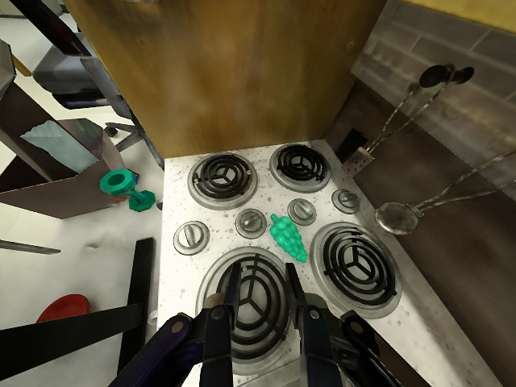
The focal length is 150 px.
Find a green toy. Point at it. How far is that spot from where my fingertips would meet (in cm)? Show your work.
Where the fingertips would meet: pixel (262, 272), depth ≈ 12.7 cm
Green toy: pixel (280, 234), depth ≈ 21.9 cm
Forward = object depth - fingertip depth = 21.9 - 12.7 = 9.2 cm
Right of the fingertips ≈ 2.8 cm
Down from the fingertips ≈ -0.7 cm
Distance = √(forward² + right² + down²) = √(9.2² + 2.8² + (-0.7)²) = 9.6 cm
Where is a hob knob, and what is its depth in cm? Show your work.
Pixel: (189, 237)
Edges: (178, 235), (202, 235)
Size in pixels = 202 - 178 = 24 px
Real size ≈ 3.5 cm
Depth = focal length · real size / size in pixels = 150 · 3.5 / 24 = 21.9 cm
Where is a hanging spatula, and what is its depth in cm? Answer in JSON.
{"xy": [362, 156], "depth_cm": 23.0}
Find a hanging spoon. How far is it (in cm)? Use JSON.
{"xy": [399, 219], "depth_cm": 20.1}
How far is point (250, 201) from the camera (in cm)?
27.7
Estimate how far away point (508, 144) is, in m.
0.132
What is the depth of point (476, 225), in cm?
17.4
